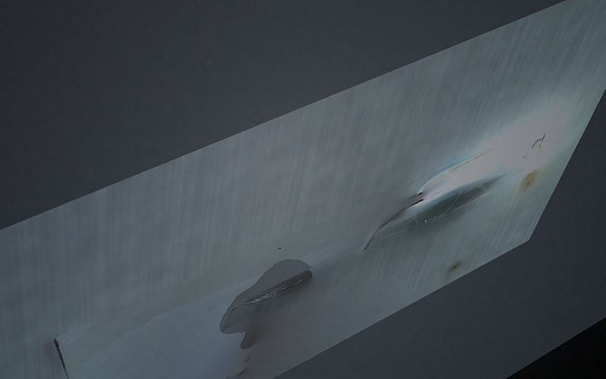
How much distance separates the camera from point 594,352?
2.65 m.
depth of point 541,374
2.58 m.
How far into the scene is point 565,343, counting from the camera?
2.65 m.
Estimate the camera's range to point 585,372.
2.60 m.
